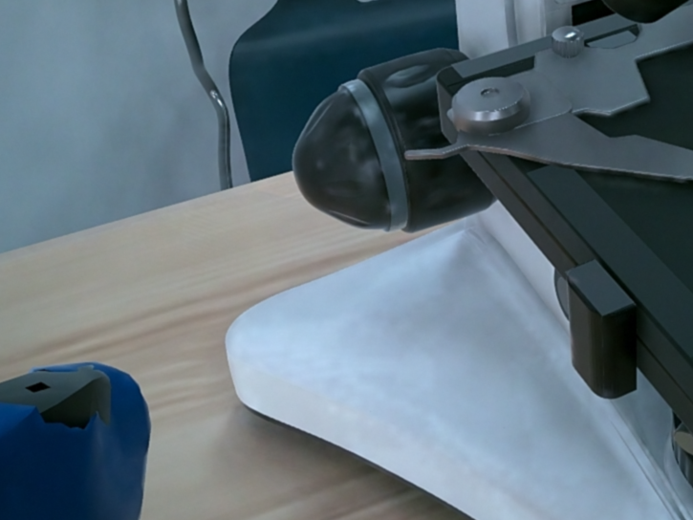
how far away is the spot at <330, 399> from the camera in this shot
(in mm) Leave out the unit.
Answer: 400
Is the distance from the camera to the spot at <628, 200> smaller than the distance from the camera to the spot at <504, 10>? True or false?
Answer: True.
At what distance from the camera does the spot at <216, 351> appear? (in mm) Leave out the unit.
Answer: 484
